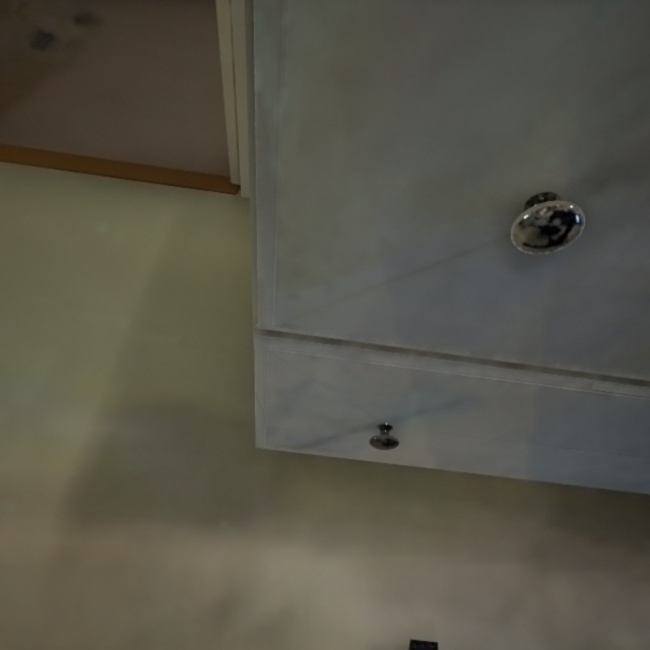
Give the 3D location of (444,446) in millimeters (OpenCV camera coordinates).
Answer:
(139, 142, 508)

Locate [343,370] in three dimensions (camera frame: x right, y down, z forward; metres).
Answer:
(0.016, 0.039, 0.372)

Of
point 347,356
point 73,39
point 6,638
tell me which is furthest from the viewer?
point 73,39

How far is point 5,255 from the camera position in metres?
0.827

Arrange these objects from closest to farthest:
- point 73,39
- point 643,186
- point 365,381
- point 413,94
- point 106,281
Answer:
point 413,94
point 643,186
point 365,381
point 106,281
point 73,39

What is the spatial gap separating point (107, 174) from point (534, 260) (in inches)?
39.09

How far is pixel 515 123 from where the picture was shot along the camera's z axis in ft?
0.594

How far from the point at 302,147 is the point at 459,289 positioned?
134 mm

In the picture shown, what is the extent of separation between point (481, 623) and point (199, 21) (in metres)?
1.726

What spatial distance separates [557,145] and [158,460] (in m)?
0.652

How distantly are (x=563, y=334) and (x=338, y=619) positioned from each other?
0.494 metres

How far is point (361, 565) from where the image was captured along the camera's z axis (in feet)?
2.020

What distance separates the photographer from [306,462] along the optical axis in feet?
2.245

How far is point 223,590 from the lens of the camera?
1.901 ft

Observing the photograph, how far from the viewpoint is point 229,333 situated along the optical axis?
794mm

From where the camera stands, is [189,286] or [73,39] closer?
[189,286]

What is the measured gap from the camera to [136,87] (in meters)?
1.170

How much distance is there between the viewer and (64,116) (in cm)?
106.9

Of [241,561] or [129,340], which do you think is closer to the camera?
[241,561]

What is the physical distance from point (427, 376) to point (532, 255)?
0.153 metres

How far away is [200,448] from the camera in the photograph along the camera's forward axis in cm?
67.6

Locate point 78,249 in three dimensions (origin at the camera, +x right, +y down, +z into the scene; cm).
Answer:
(-48.4, -14.9, 85.5)

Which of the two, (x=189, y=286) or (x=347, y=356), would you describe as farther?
(x=189, y=286)
